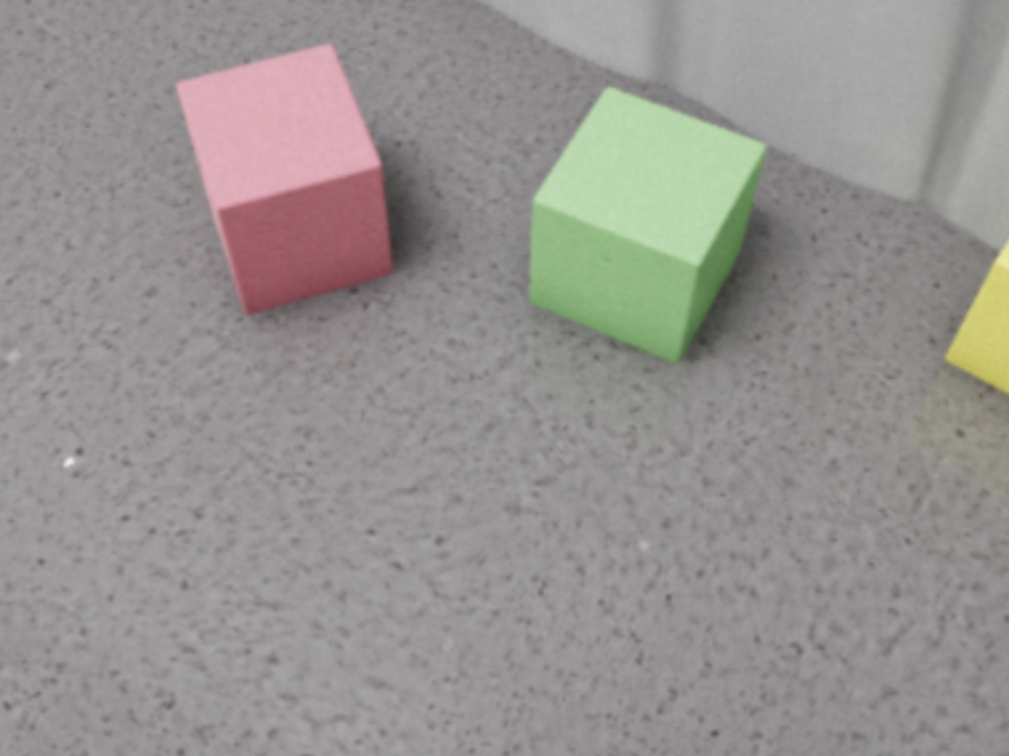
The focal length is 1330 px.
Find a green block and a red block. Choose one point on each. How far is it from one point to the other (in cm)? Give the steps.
Green block: at (622, 240), depth ≈ 39.1 cm
Red block: at (333, 234), depth ≈ 42.1 cm
Offset in the image plane ≈ 8.8 cm
Depth offset = 42.1 − 39.1 = 3.0 cm
Total distance = √(offset in the image plane² + depth offset²) = √(8.8² + 3.0²) = 9.3 cm
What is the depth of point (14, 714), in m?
0.37
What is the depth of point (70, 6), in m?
0.52
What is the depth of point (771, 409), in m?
0.42
